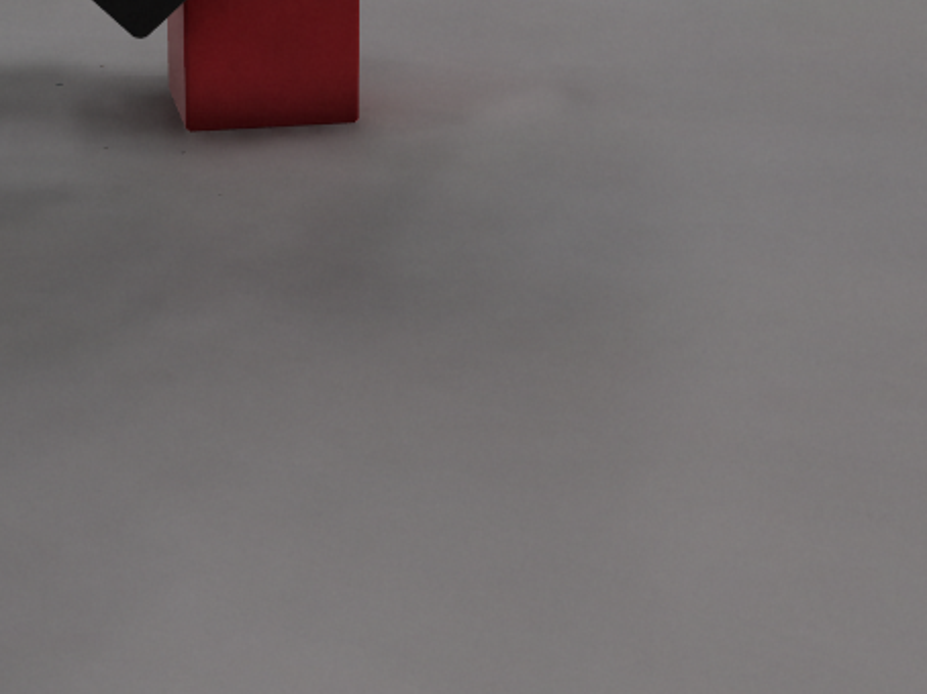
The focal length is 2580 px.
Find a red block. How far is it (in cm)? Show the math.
Pixel: (299, 19)
Edge pixels: (167, 29), (359, 29)
Span in the image = 359 − 167 = 192 px
True span ≈ 3.5 cm
Depth = focal length × true span ÷ span in the image = 2580 × 3.5 ÷ 192 = 47.0 cm
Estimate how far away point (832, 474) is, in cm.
29.8
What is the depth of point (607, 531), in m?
0.284
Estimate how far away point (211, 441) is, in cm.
30.9
